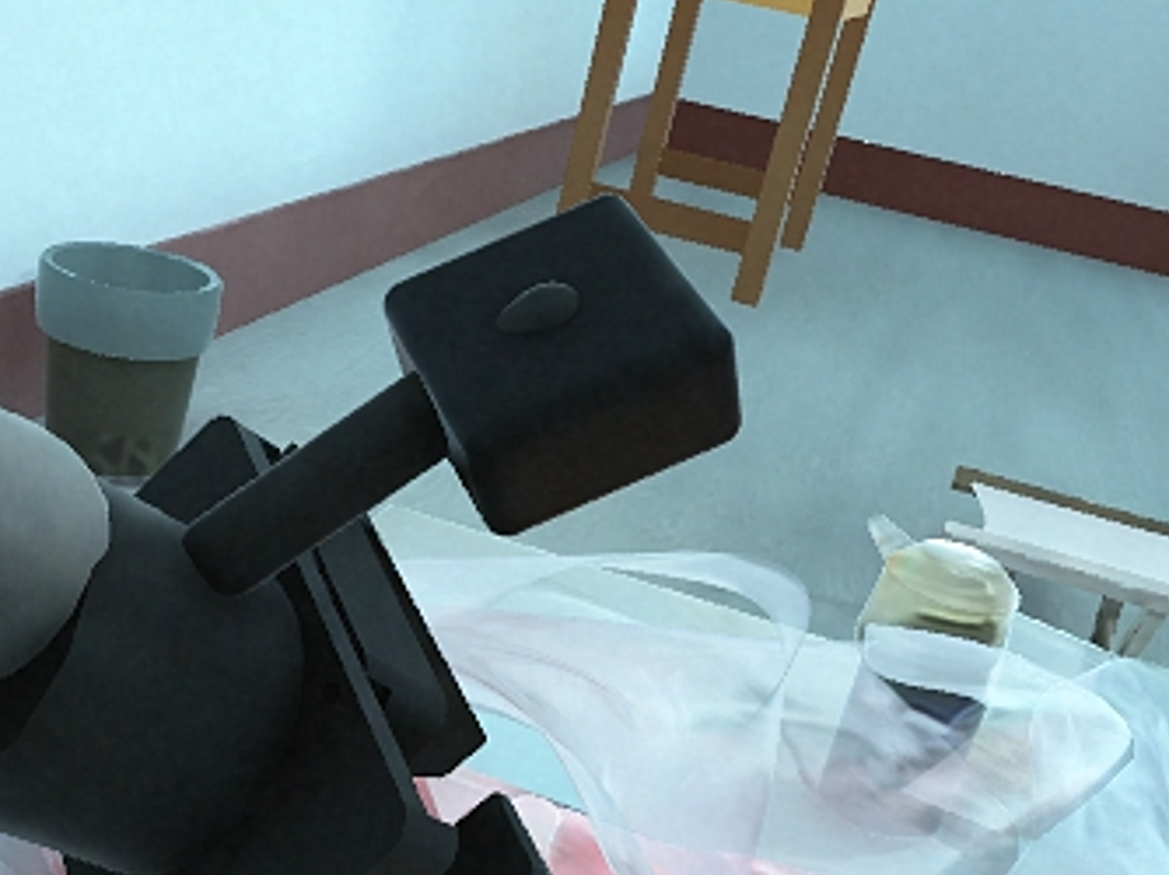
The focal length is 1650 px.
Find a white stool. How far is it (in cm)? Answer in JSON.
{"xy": [1016, 516], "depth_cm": 185.1}
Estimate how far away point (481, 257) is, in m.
0.253
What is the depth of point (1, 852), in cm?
62.4
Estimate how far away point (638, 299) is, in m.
0.239
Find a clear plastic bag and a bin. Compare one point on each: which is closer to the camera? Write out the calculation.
Clear plastic bag: at (736, 827), depth: about 47.1 cm
Bin: at (113, 295), depth: about 204.8 cm
Depths: 47.1 < 204.8
Answer: clear plastic bag
